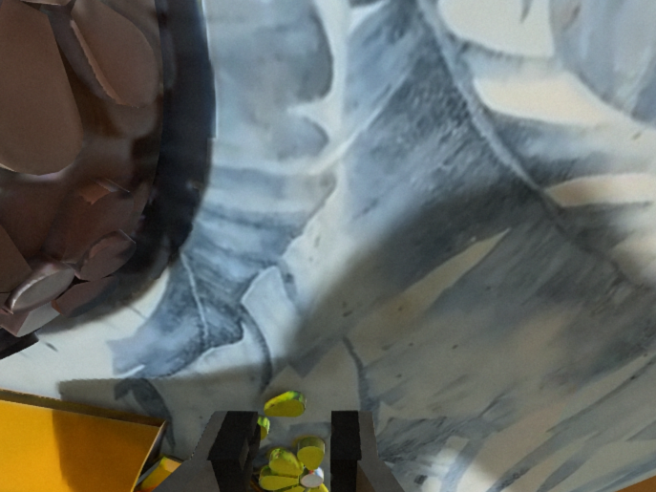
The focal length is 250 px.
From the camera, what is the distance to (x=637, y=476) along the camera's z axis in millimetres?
135

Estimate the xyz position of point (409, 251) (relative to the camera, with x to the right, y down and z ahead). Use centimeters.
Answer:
(3.0, 0.3, 9.0)

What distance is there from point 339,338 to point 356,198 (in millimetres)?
57

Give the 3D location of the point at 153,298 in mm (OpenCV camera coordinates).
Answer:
(-64, 20, 97)

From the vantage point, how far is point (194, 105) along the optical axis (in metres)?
0.076

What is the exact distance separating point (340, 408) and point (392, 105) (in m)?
0.125

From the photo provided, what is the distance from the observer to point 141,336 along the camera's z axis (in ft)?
0.337

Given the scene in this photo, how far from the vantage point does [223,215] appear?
0.283 feet

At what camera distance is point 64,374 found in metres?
0.109

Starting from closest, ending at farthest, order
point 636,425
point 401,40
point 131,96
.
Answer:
point 131,96
point 401,40
point 636,425

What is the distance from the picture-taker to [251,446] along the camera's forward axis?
0.086 m

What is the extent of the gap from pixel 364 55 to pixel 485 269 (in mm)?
81

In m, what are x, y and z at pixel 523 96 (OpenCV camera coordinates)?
(0.058, -0.043, 0.074)

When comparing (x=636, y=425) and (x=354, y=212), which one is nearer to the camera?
(x=354, y=212)

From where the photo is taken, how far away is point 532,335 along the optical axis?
4.02 inches

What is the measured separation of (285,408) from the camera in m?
0.110

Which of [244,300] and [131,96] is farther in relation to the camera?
[244,300]

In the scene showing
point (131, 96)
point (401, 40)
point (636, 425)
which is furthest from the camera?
point (636, 425)

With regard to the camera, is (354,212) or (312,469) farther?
(312,469)

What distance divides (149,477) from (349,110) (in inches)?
7.34

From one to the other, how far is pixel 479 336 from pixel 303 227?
0.282ft

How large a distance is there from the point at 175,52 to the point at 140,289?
3.03 inches

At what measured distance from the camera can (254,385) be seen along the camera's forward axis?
0.111m
